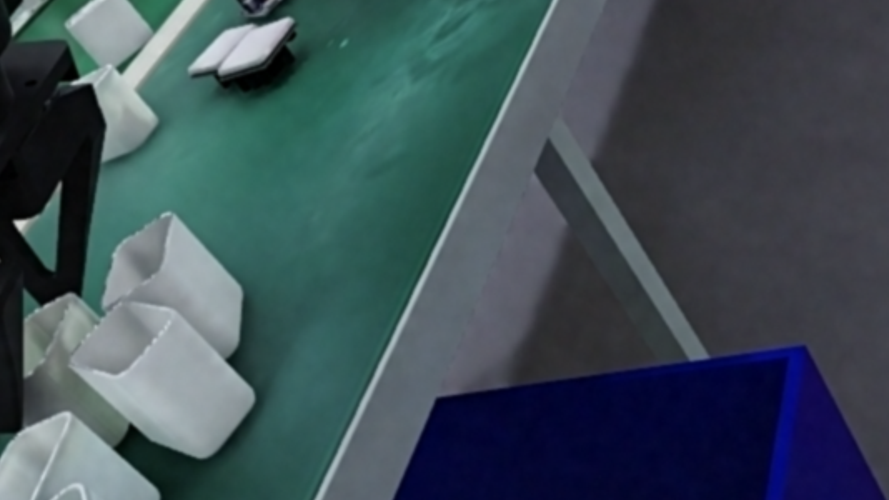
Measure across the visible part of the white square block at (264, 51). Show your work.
True size ~ 4.6 cm
Endpoints: (233, 81), (297, 22)
Size in pixels = sqrt((297 - 233)**2 + (81 - 22)**2) = 87 px
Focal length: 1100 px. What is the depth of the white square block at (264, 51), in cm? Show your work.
Depth = focal length * true size / size in pixels = 1100 * 4.6 / 87 = 58.2 cm
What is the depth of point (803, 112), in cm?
164.9
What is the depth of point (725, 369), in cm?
48.9
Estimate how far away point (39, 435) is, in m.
0.343
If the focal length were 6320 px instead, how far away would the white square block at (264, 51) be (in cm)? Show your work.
Depth = focal length * true size / size in pixels = 6320 * 4.6 / 87 = 334.2 cm
